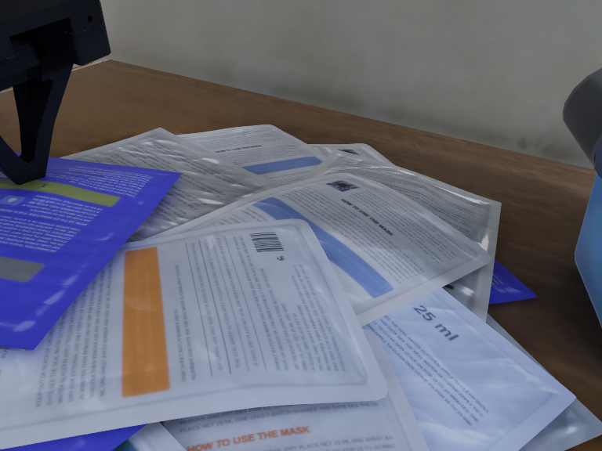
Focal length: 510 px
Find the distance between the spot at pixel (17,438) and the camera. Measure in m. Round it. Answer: 0.15 m
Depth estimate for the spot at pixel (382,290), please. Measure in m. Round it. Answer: 0.24 m
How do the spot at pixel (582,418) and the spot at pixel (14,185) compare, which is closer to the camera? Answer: the spot at pixel (582,418)
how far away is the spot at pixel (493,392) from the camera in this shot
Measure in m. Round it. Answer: 0.20 m
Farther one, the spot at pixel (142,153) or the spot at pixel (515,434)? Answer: the spot at pixel (142,153)
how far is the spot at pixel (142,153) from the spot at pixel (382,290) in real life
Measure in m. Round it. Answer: 0.20 m
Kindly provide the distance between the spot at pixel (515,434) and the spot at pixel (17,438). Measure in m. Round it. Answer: 0.17 m
